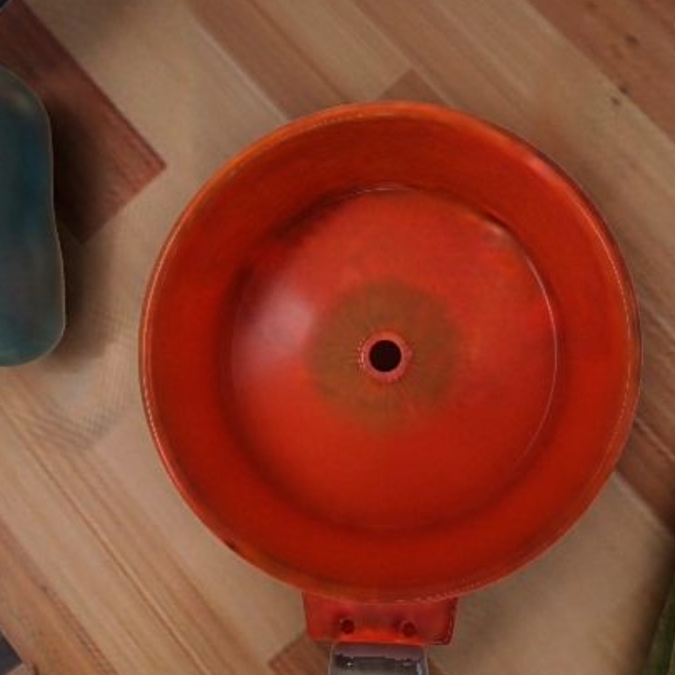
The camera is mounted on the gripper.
(1) Is the distance from the camera to the spot at pixel (602, 450) greater than the distance to the red pot seen at (320, 387)?
Solution: no
(2) Tell me the distance from the viewpoint to the spot at pixel (600, 339).
Solution: 8.7 cm
(3) Please report the distance between the lens and the spot at pixel (569, 477).
Solution: 8.3 cm
(4) What distance is the spot at pixel (622, 125) from the camera at?
Solution: 10.9 cm
(5) So how far away from us is the spot at pixel (467, 192) in this picture?
Solution: 10.6 cm
(6) Depth reading at the spot at pixel (637, 539)?
Solution: 9.9 cm
(7) how far the red pot seen at (320, 387) from the spot at pixel (467, 192)
Solution: 5.4 cm
(8) I'd like the distance from the camera to the spot at pixel (662, 429).
Solution: 10.1 cm
